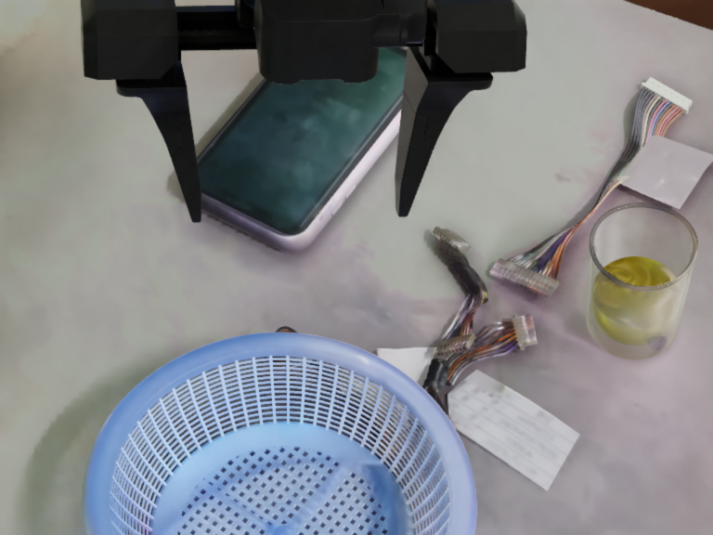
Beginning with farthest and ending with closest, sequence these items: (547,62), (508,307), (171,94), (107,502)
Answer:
(547,62)
(508,307)
(107,502)
(171,94)

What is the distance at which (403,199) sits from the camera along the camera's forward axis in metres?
1.089

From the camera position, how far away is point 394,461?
1.261 metres

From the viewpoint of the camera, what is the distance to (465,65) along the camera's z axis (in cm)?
104.6

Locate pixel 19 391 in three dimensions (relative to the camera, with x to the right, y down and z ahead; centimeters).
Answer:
(-17.4, 6.4, 128.1)

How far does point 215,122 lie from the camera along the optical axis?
1.394 metres

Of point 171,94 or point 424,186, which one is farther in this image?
point 424,186

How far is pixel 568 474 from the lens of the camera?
1260 millimetres

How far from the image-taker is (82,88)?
140.6 cm

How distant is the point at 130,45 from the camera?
102.4 centimetres

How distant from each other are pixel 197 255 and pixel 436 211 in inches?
5.28

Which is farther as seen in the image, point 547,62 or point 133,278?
point 547,62

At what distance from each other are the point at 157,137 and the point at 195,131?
0.022m

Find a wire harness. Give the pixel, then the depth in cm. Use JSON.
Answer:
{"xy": [461, 334], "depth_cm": 129.2}

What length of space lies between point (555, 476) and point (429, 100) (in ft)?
0.902

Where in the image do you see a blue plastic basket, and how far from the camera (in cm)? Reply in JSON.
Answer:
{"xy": [374, 371], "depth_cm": 123.9}

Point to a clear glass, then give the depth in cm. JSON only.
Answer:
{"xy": [648, 242], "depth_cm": 130.1}

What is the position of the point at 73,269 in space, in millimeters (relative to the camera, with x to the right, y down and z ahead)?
(-151, 1, 1329)

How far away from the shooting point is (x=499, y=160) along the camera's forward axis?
4.538ft

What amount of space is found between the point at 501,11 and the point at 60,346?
1.194 ft
